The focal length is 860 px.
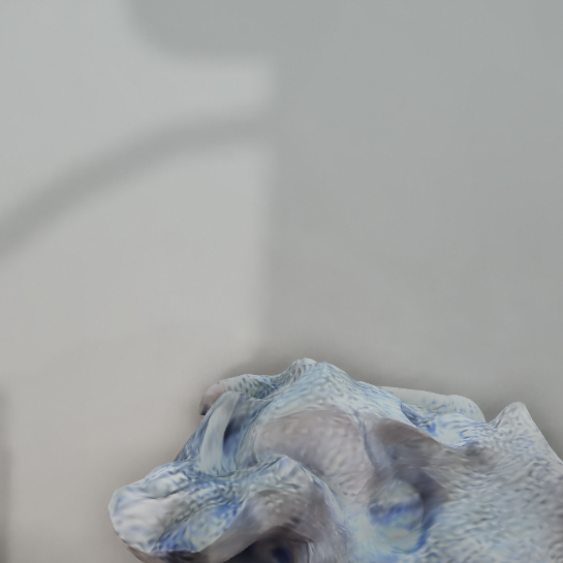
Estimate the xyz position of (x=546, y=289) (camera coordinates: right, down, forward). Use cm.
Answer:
(3.0, 0.1, 9.7)

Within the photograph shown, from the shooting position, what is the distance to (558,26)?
0.325ft

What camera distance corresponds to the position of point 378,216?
3.88 inches

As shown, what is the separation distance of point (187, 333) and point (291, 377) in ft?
0.05

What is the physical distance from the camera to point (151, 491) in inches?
2.76

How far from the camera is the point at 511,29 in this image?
0.10 metres

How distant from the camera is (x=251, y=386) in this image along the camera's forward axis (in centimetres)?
9.1

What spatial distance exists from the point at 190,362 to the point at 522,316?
38mm

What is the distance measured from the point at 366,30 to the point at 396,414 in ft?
0.15

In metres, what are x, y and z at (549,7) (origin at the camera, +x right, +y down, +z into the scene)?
(0.031, -0.031, 0.099)

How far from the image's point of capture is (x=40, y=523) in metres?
0.10

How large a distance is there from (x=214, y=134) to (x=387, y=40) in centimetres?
2.3

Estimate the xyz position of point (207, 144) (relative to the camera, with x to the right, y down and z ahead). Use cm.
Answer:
(-0.9, -1.6, 10.0)

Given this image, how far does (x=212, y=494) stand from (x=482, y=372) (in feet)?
0.14

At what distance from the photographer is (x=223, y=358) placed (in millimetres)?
98

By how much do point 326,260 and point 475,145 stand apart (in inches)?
0.85

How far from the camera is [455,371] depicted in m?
0.10

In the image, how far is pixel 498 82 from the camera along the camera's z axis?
3.90 inches
